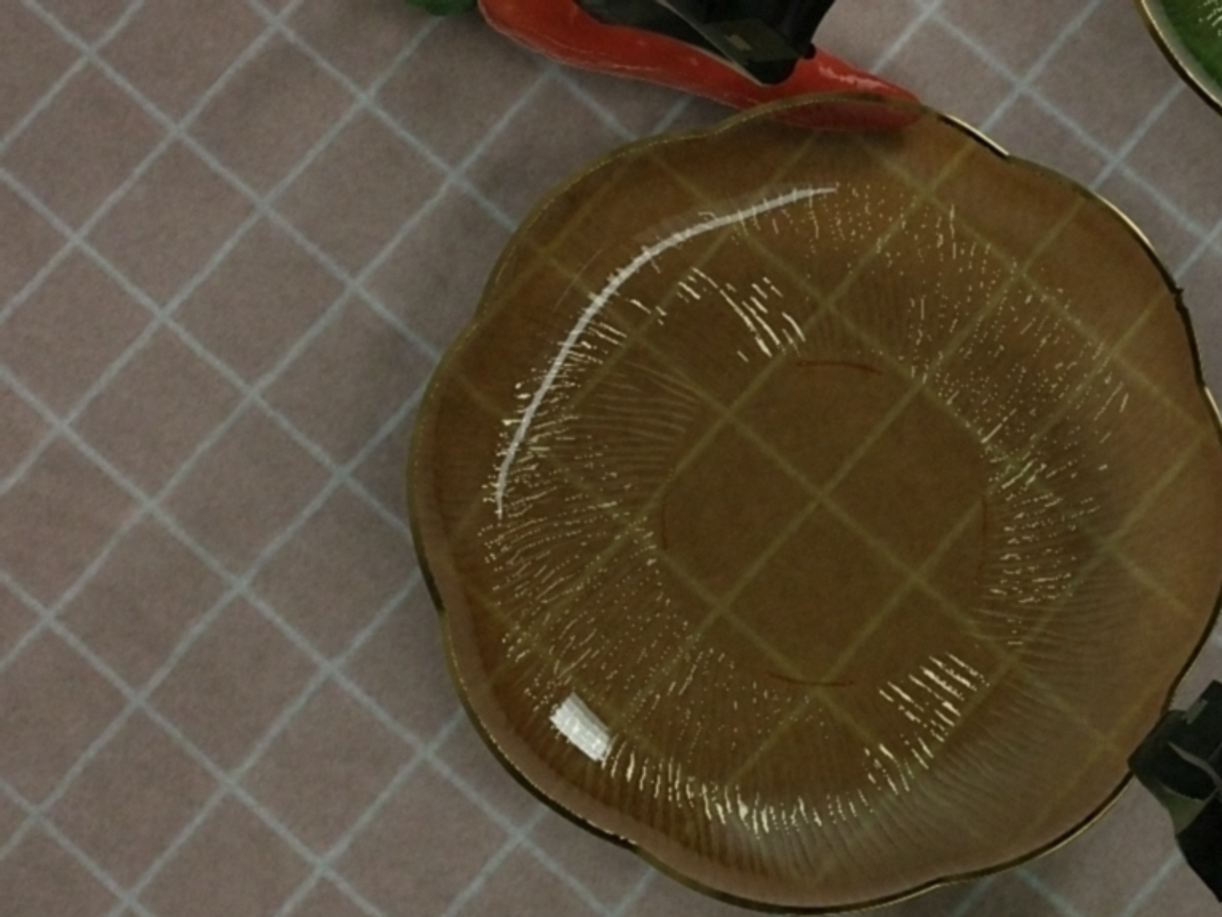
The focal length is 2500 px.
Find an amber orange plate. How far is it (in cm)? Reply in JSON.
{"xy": [863, 593], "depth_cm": 78.2}
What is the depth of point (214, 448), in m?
0.793
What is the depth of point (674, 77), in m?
0.791
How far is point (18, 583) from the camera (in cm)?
78.7
